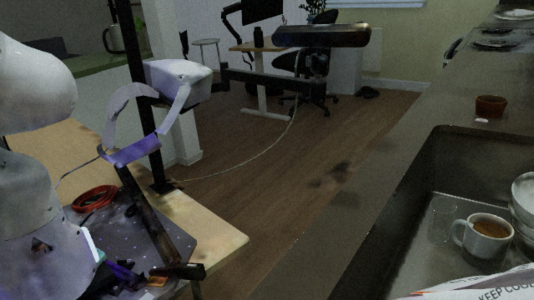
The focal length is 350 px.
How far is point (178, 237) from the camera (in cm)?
75.3
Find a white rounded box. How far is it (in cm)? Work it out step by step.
Pixel: (163, 75)
Edge pixels: (101, 157), (193, 62)
Apparent span = √((193 − 101)² + (157 − 62)²) = 132 px
Physical span ≈ 31.6 cm
Distance = focal length × physical span ÷ apparent span = 350 × 31.6 ÷ 132 = 83.8 cm
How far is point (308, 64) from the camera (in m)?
0.712
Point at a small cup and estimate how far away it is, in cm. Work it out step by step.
Pixel: (489, 248)
Edge pixels: (470, 264), (488, 213)
Apparent span = √((488 − 470)² + (264 − 213)²) = 54 px
Physical span ≈ 12.4 cm
Distance = focal length × physical span ÷ apparent span = 350 × 12.4 ÷ 54 = 80.4 cm
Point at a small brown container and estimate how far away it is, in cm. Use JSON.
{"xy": [484, 110], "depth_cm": 97.2}
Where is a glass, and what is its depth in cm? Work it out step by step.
Pixel: (441, 211)
Edge pixels: (439, 244), (444, 197)
Apparent span = √((444 − 439)² + (244 − 197)²) = 47 px
Physical span ≈ 11.3 cm
Distance = focal length × physical span ÷ apparent span = 350 × 11.3 ÷ 47 = 84.1 cm
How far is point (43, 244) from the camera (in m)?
0.528
